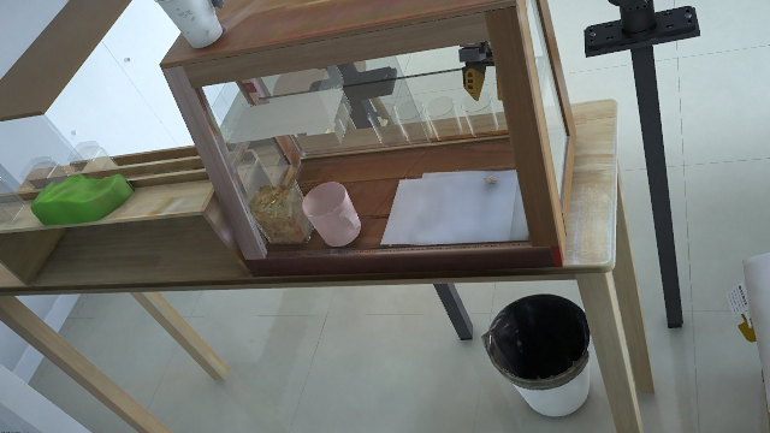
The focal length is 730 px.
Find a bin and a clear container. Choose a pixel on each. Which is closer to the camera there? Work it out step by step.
Bin: at (538, 345), depth ≈ 210.4 cm
Clear container: at (100, 159), depth ≈ 155.4 cm
Depths: 155.4 < 210.4
Closer to the camera: clear container
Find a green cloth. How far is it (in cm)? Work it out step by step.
Pixel: (84, 205)
Edge pixels: (32, 202), (132, 194)
Span in the image = √((132 - 32)² + (202 - 194)²) = 100 px
True span ≈ 19.0 cm
Distance = focal length × true span / span in the image = 730 × 19.0 / 100 = 138.7 cm
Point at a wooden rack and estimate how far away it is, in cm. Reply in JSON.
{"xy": [152, 179], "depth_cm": 132.7}
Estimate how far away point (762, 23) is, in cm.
282.4
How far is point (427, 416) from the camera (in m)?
2.170
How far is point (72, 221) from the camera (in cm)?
134.1
